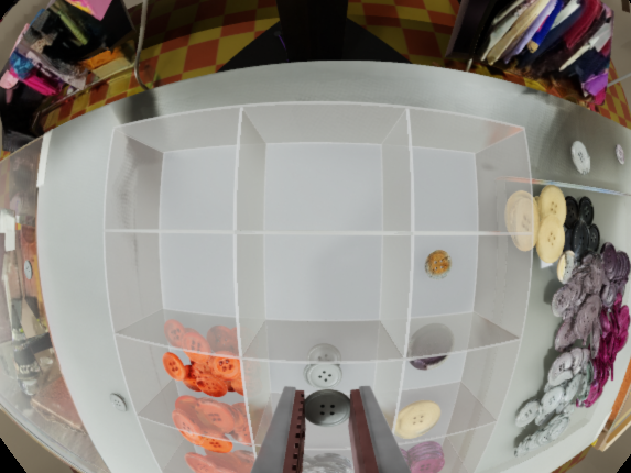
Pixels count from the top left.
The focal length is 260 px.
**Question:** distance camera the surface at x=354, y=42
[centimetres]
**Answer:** 79.7 centimetres

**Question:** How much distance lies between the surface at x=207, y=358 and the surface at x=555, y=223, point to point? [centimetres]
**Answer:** 21.3 centimetres

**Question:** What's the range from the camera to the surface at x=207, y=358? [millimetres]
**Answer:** 115 millimetres

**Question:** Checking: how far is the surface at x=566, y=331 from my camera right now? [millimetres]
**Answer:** 122 millimetres

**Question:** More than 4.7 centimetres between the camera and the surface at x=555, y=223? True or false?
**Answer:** True

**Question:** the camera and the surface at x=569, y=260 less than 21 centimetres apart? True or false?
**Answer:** True

